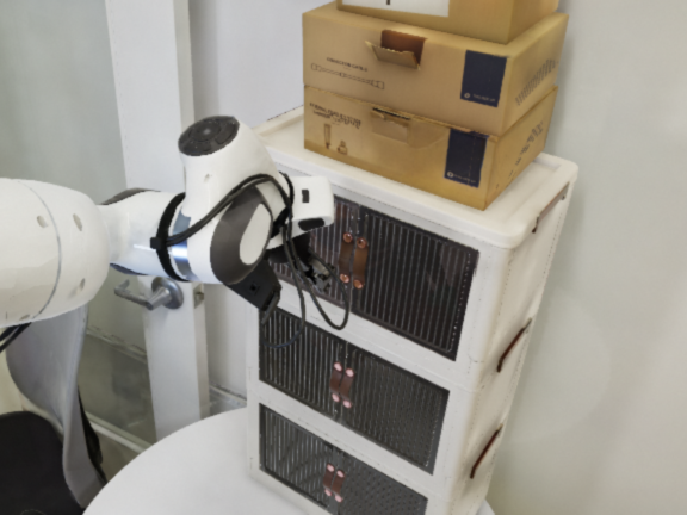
Question: I'd like to know which is nearer the camera: the spot at pixel (668, 438) or the brown cardboard box @ (452, 160).
A. the brown cardboard box @ (452, 160)
B. the spot at pixel (668, 438)
Answer: A

Question: Looking at this photo, what's the depth of the cabinet tier @ (424, 450)?
A. 35.3 centimetres
B. 115.5 centimetres
C. 63.8 centimetres
Answer: B

Question: Distance of the spot at pixel (268, 81) from the lens?
A. 232.7 centimetres
B. 138.7 centimetres
Answer: B

Question: What's the range from the camera to the spot at pixel (460, 367)?
A. 101.3 centimetres
B. 18.6 centimetres
C. 57.6 centimetres
D. 32.8 centimetres
Answer: A

Question: Tell me the distance from the viewpoint to the spot at pixel (416, 18).
A. 28.5 centimetres
B. 90.2 centimetres
C. 41.9 centimetres
D. 61.4 centimetres
Answer: B

Question: Distance, the brown cardboard box @ (452, 160) to the spot at pixel (460, 367)?
A. 19.5 centimetres
B. 7.4 centimetres
C. 12.0 centimetres
D. 31.8 centimetres
Answer: D

Question: The spot at pixel (422, 357) — depth?
A. 55.0 centimetres
B. 105.0 centimetres
Answer: B

